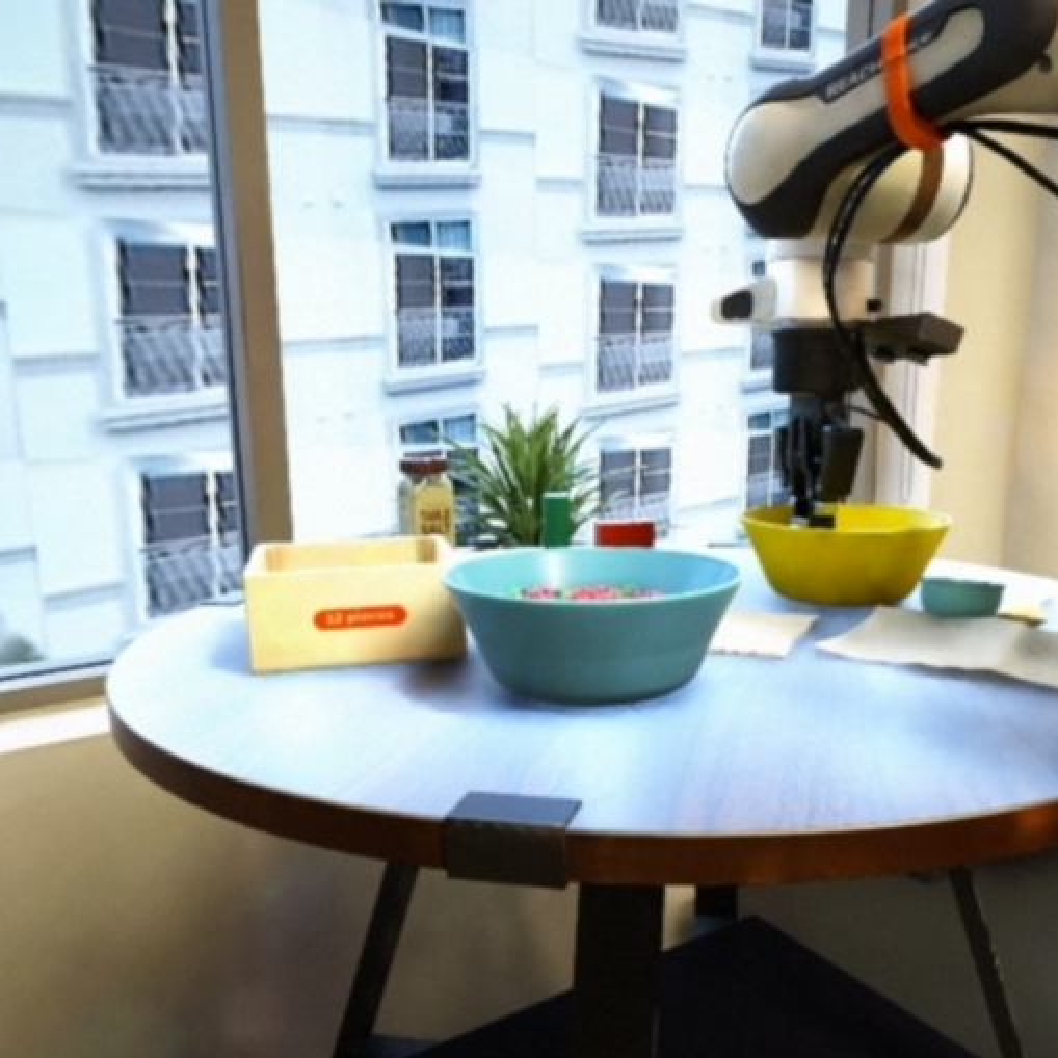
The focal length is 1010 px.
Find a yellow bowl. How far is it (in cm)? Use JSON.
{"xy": [898, 549], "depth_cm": 77.4}
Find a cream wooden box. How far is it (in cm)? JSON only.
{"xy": [300, 593], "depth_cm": 61.3}
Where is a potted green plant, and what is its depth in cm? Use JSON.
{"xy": [524, 477], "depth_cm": 144.8}
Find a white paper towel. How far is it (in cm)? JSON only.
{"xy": [907, 635], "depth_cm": 69.9}
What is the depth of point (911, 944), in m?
1.540
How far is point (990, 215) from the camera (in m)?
1.998
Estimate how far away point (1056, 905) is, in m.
1.653
